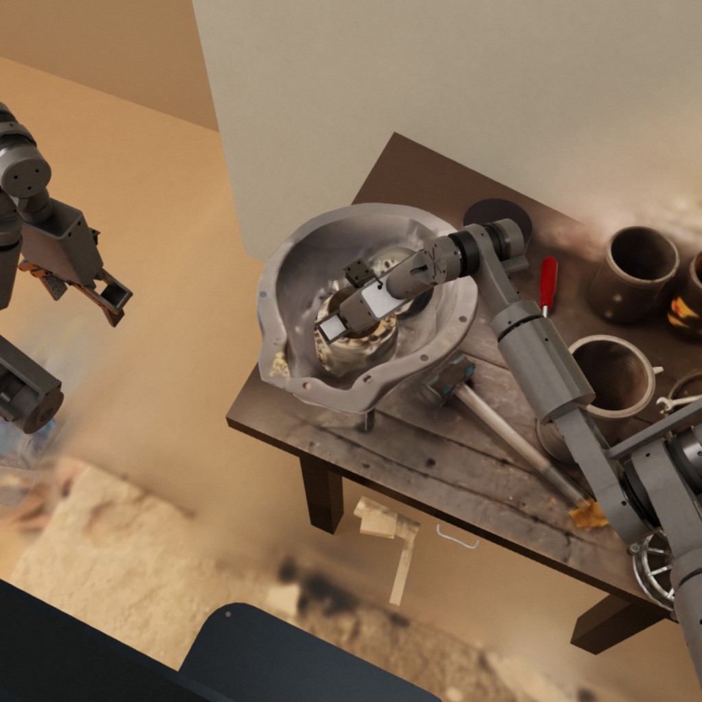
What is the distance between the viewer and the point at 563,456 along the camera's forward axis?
112.3cm

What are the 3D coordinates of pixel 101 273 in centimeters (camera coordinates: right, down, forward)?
(-30.2, -9.3, 92.7)

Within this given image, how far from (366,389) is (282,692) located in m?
0.760

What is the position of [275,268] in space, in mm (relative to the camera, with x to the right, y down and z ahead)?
(-108, -118, 1096)

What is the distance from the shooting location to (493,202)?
51.36 inches

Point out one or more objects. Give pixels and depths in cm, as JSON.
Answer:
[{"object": "sledgehammer", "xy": [460, 373], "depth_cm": 116.4}, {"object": "sleeve", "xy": [639, 267], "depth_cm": 127.2}]

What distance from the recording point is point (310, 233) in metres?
1.127

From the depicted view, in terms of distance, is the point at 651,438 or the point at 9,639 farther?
the point at 651,438

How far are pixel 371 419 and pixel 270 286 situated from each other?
24.3 cm

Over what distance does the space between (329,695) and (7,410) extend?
907 mm

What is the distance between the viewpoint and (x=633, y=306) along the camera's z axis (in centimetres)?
121.5

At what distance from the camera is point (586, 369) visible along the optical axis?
1.100m

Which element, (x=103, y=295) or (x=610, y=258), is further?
(x=610, y=258)

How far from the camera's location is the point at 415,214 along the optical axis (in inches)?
45.00

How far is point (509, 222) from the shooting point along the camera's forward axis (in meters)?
0.776

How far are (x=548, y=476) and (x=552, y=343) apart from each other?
0.456 meters

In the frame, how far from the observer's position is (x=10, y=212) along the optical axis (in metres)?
0.762

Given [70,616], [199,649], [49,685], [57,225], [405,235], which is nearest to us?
[49,685]
